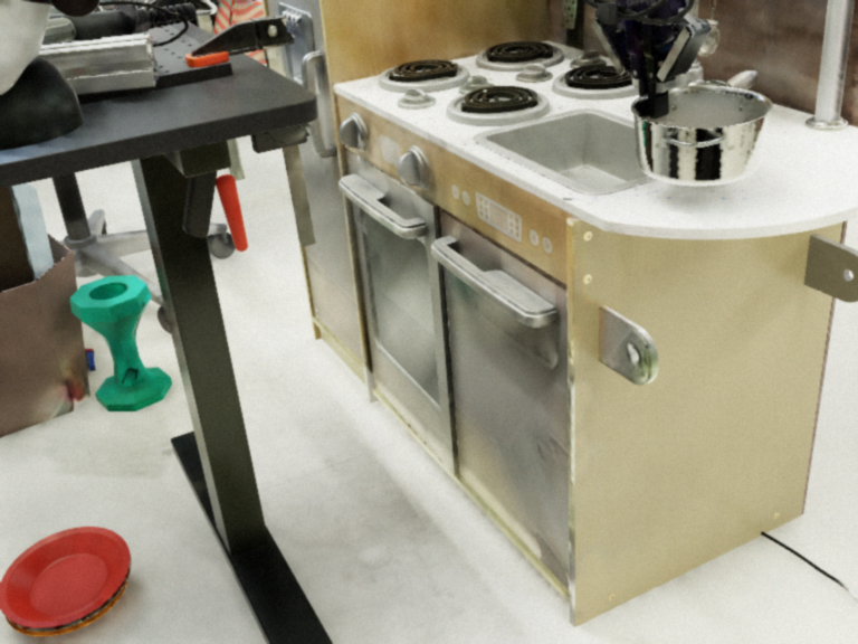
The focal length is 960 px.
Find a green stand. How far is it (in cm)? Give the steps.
Position in the image: (116, 318)
Opposite edges: (103, 277), (141, 409)
Size in the image = sqrt((141 - 103)^2 + (409 - 277)^2) = 137 px
Physical size ≈ 24.7 cm
Distance from the camera = focal length * physical size / size in the image = 960 * 24.7 / 137 = 173.1 cm
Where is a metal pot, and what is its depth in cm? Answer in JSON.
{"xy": [697, 119], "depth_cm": 97.2}
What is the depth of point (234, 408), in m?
1.23
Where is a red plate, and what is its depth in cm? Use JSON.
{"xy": [62, 565], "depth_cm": 134.3}
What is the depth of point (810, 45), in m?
1.11
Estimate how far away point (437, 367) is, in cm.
138.3
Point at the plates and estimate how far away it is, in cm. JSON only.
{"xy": [89, 621], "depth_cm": 125.1}
